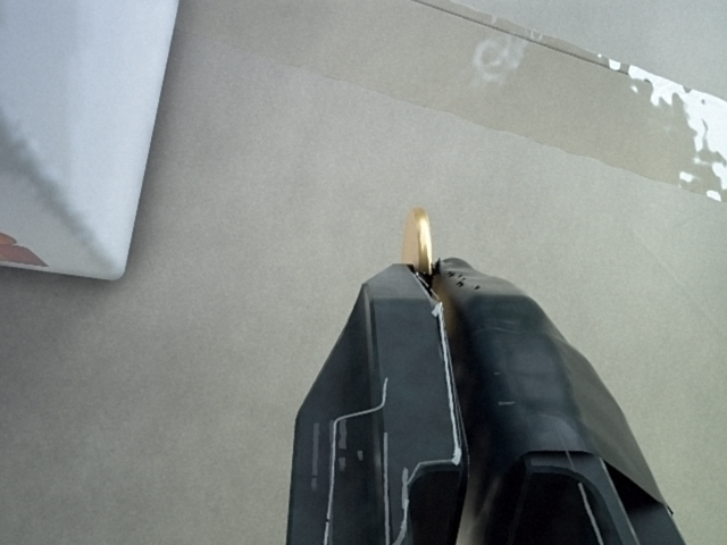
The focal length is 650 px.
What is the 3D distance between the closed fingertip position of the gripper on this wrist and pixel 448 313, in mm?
23

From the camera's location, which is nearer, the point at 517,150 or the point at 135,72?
the point at 135,72

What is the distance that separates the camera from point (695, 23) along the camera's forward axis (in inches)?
10.33

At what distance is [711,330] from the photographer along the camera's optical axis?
231 mm

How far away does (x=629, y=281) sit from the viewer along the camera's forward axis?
22.9 cm

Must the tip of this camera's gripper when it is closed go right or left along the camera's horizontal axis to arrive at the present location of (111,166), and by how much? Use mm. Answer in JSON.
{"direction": "left", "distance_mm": 72}

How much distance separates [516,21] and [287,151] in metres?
0.105

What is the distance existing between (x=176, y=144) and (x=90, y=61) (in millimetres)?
77

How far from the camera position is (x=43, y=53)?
0.353 feet

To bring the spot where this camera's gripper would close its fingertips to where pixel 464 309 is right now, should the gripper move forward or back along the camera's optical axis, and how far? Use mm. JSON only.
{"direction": "back", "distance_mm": 31}

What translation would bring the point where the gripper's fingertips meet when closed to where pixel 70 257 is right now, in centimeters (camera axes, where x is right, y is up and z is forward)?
(-8.6, 0.5, 6.4)

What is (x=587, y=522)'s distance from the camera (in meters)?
0.055

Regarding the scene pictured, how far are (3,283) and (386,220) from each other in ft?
0.389

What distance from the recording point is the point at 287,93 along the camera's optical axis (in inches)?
8.72

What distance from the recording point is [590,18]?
25.3 cm

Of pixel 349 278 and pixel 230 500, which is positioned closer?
pixel 230 500

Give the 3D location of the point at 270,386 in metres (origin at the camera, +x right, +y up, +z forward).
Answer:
(-0.028, -0.035, 0.198)

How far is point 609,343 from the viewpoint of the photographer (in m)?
0.222

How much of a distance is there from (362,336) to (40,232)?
0.346 feet

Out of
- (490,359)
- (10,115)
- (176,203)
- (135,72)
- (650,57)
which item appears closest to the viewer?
(490,359)

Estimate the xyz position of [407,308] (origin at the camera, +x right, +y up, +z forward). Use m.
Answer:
(0.005, -0.004, 0.074)

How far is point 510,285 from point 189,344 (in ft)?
0.445

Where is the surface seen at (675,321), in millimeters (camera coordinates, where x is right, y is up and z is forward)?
(110, -17, 229)

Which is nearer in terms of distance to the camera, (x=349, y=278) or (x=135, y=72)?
(x=135, y=72)

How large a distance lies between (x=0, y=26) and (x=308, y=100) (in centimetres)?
13.8

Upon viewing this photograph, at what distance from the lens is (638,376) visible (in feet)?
0.726

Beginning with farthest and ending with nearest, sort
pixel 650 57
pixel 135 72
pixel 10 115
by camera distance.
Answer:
pixel 650 57
pixel 135 72
pixel 10 115
